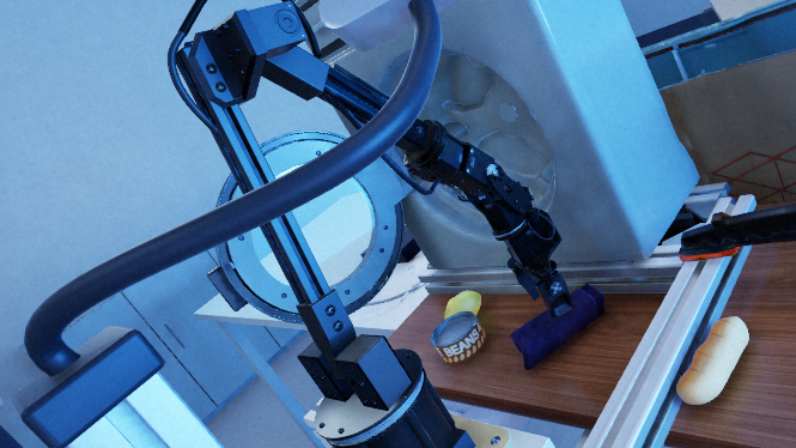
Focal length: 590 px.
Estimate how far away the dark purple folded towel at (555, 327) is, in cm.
66.0
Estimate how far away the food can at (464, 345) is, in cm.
75.9
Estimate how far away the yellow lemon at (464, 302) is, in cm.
83.3
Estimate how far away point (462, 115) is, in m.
0.850
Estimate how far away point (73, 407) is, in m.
0.211
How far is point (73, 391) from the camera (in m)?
0.212
